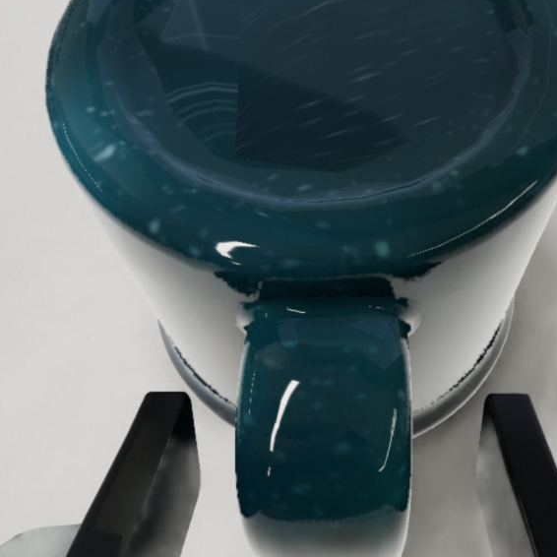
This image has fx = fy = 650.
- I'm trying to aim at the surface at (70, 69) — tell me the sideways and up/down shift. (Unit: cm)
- left: 4.4 centimeters, then up: 5.8 centimeters
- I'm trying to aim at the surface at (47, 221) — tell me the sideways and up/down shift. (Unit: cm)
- left: 9.3 centimeters, then up: 0.0 centimeters
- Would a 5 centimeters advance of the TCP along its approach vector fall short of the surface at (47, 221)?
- yes
